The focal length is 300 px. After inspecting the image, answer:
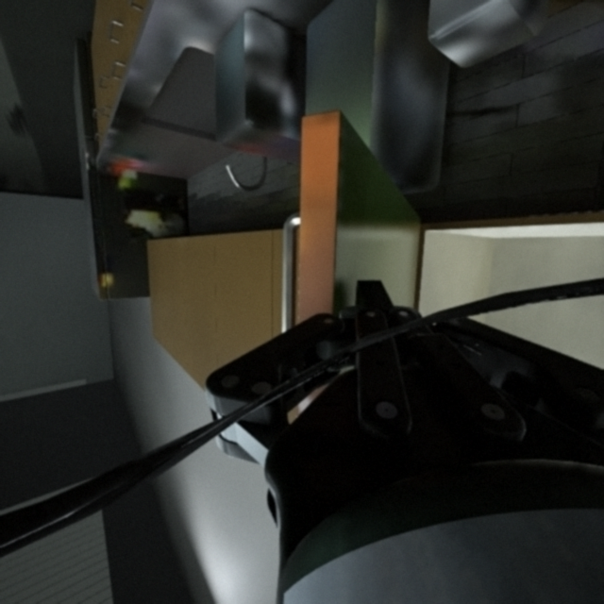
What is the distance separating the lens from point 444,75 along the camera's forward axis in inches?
28.39

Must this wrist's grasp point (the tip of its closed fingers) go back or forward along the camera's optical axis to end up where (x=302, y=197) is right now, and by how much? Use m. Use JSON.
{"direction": "back", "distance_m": 0.026}

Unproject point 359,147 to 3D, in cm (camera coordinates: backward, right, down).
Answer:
(-16.2, 3.0, -8.2)

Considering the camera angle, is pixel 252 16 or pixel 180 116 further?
pixel 180 116

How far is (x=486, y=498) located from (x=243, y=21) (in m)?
0.97

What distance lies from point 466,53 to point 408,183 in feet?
0.81

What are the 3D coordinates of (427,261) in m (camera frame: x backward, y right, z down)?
(-0.565, 0.234, -0.074)

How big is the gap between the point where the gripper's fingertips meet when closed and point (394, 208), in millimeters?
148

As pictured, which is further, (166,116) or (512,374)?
(166,116)

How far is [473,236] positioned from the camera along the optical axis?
2.156ft

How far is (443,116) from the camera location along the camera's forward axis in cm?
74.2

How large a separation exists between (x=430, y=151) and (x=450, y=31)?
9.46 inches

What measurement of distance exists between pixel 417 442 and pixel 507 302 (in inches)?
1.49

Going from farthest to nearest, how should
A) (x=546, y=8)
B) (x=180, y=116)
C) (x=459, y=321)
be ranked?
(x=180, y=116) > (x=546, y=8) > (x=459, y=321)

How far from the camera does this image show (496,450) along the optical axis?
0.07 m

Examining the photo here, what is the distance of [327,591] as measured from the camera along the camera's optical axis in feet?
0.12

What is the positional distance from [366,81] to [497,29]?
0.737 ft

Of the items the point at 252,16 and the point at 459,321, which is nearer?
the point at 459,321

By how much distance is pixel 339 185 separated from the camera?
13.9 cm

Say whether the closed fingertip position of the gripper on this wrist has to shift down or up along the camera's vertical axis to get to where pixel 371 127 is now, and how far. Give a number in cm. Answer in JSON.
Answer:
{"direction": "up", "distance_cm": 35.3}

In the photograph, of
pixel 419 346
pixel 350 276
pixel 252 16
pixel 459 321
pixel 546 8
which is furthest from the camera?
pixel 252 16

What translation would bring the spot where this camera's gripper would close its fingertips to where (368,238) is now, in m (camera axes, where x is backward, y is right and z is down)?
(-0.027, 0.007, -0.039)

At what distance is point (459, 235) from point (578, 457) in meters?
0.63

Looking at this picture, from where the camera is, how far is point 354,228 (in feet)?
0.55

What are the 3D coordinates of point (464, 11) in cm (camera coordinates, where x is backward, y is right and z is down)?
(-49.3, 26.3, -47.0)

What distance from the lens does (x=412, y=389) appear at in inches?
3.51

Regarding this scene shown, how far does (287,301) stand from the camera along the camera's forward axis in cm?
21.4
